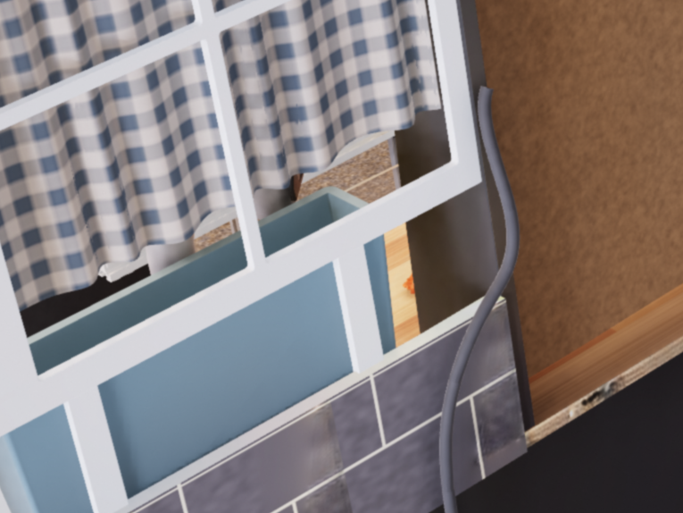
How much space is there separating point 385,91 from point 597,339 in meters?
0.28

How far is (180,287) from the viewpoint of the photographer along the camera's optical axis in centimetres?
109.4

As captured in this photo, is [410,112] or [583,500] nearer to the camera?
[410,112]

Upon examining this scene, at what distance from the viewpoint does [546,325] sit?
1258mm

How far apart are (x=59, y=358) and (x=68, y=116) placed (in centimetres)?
14.5

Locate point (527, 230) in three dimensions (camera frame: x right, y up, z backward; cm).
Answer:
(11.2, 1.6, -122.0)

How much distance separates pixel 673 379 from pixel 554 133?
0.650 feet

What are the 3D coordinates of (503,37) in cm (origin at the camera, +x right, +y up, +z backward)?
(9.3, 12.5, -115.7)

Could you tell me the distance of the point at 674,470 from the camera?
133.3 centimetres

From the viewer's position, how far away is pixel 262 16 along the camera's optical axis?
1.03 meters

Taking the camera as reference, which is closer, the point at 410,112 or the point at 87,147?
the point at 87,147

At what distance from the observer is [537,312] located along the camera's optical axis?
1249mm

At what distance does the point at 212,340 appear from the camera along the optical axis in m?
1.06

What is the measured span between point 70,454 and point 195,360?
8.2cm

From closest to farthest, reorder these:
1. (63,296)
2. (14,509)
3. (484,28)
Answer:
1. (14,509)
2. (484,28)
3. (63,296)

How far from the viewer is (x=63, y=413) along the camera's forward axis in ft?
3.33

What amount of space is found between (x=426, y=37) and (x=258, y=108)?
111 millimetres

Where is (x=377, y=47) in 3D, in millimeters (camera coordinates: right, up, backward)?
(19, 111, -1079)

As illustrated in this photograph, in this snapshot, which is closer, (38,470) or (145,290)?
(38,470)

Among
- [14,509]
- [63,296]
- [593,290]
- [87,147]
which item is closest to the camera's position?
[87,147]

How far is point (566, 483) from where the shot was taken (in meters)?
1.27

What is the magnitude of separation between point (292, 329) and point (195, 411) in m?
0.07

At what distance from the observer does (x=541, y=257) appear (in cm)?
123.5
